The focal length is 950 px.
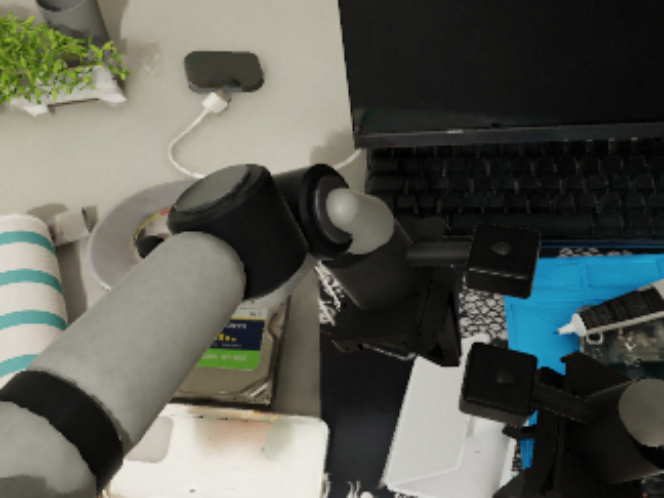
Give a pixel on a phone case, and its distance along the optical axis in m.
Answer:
(283, 462), 0.736 m

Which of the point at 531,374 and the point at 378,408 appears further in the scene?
the point at 378,408

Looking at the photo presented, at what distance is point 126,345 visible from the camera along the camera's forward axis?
43.1 centimetres

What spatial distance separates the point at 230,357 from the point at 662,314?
34.5cm

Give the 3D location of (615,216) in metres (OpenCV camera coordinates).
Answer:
(0.238, -0.028, 0.801)

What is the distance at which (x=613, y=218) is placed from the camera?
2.624ft

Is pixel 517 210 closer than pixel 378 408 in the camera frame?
No

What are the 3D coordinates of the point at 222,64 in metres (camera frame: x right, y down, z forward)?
(-0.113, -0.191, 0.975)

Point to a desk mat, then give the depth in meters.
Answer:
[355,466], 0.733 meters

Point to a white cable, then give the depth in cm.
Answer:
[216,103], 94.9 cm

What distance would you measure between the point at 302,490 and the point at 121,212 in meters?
0.32

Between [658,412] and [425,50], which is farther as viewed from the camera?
[425,50]

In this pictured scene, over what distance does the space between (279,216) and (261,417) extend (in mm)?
281

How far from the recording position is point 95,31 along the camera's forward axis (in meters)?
0.97

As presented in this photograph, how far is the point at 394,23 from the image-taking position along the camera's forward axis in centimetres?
68.6

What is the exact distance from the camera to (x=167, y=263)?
1.552ft

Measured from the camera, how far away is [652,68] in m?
0.72

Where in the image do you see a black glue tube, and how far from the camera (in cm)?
[607,314], 75.4 cm

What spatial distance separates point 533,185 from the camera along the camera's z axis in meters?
0.82

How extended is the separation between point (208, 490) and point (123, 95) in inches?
17.12

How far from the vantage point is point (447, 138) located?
78.7 centimetres
